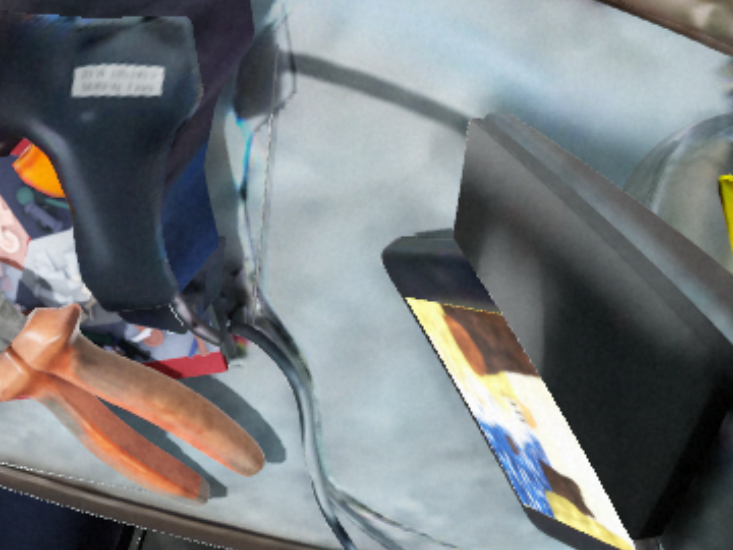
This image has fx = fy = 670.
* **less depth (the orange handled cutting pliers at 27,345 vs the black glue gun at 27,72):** The black glue gun
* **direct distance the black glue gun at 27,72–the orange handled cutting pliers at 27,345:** 4.0in
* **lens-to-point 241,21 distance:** 7.6in
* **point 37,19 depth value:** 6.8in
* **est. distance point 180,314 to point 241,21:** 3.9in
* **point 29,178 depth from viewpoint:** 7.9in
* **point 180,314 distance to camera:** 8.7in
